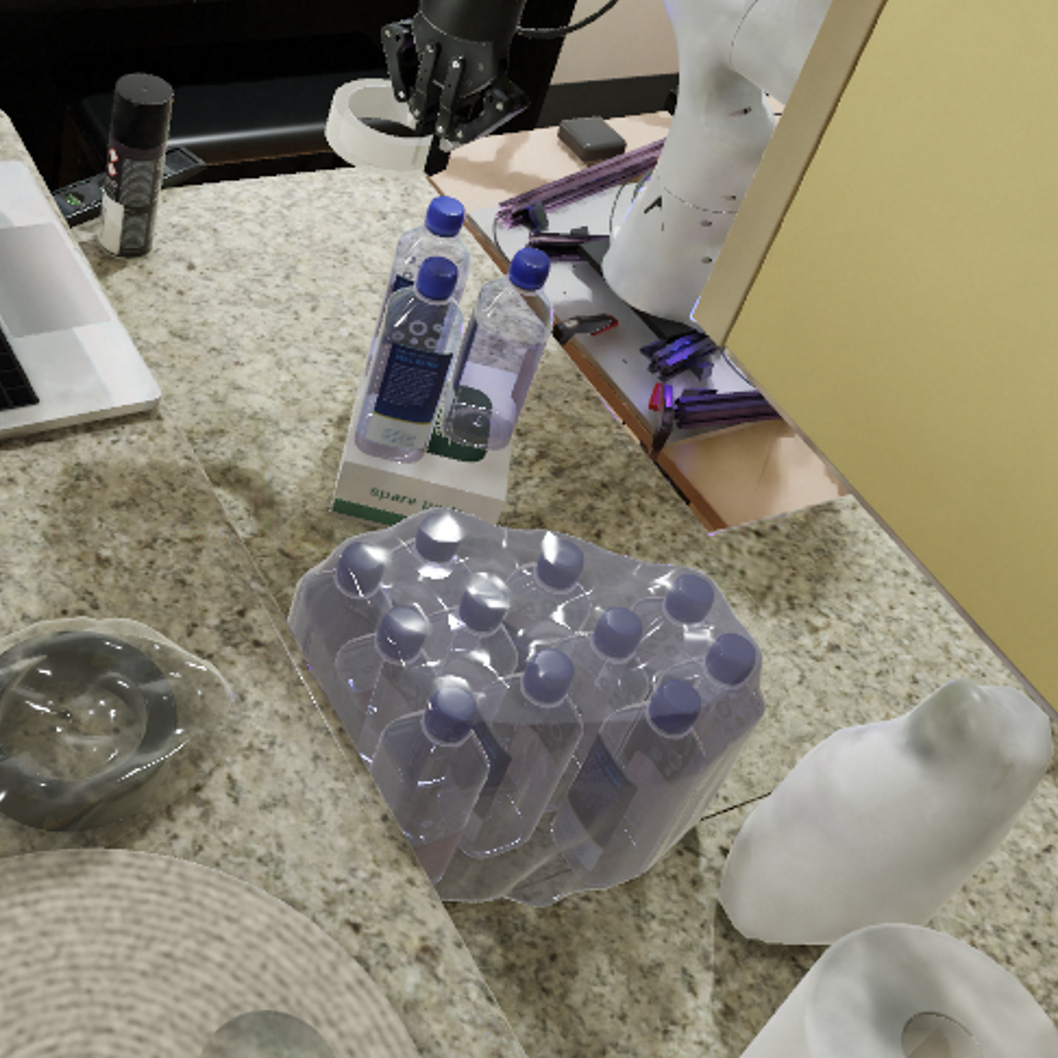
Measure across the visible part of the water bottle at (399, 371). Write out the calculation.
Real size ≈ 6.2 cm
Edges: (370, 363), (448, 385)
Apparent size = √((448 − 370)² + (385 − 363)²) = 81 px
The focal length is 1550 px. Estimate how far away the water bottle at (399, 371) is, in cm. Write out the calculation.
Depth = focal length × real size / apparent size = 1550 × 6.2 / 81 = 118.6 cm
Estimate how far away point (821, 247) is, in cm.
51.7
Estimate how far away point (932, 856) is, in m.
0.979
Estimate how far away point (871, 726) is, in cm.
101.4
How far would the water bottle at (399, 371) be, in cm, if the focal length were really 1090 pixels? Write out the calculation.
Depth = focal length × real size / apparent size = 1090 × 6.2 / 81 = 83.4 cm
